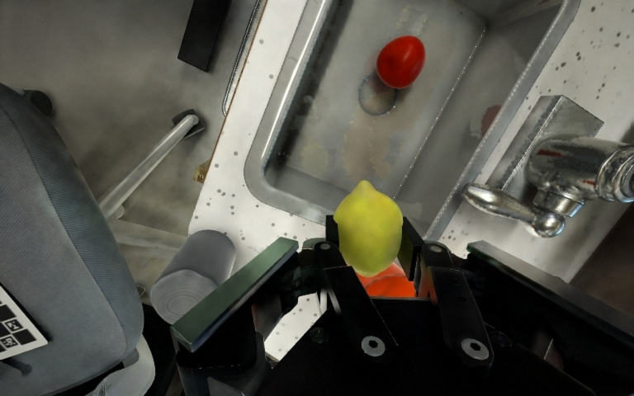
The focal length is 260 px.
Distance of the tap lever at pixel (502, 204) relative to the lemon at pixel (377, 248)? 12.8 cm
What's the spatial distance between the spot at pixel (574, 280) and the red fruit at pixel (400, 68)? 29.3 cm
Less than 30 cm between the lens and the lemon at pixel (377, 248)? yep
